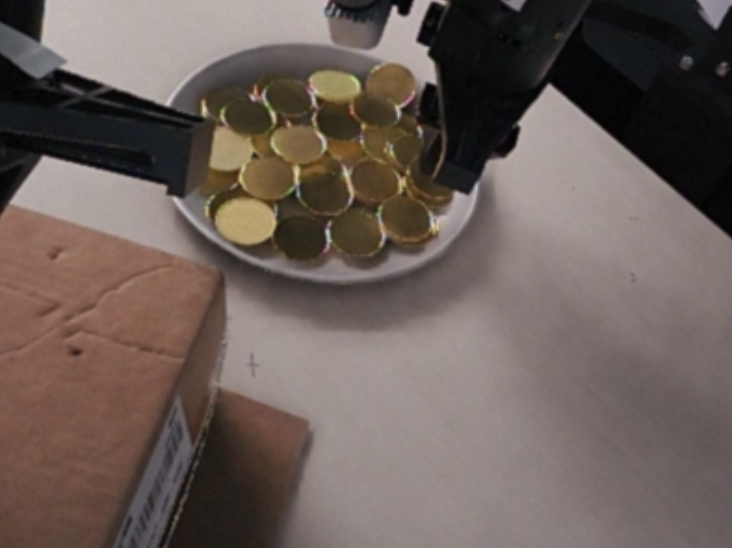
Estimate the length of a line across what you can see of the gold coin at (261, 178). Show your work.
Real size ≈ 3.4 cm
Endpoints: (239, 178), (297, 178)
Size in the image = 297 − 239 = 58 px
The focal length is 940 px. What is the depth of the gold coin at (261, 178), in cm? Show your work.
Depth = focal length × real size ÷ size in the image = 940 × 3.4 ÷ 58 = 55.1 cm
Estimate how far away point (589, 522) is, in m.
0.464
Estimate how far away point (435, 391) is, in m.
0.495
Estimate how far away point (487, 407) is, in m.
0.495
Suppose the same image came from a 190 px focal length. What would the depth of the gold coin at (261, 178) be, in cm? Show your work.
Depth = focal length × real size ÷ size in the image = 190 × 3.4 ÷ 58 = 11.1 cm
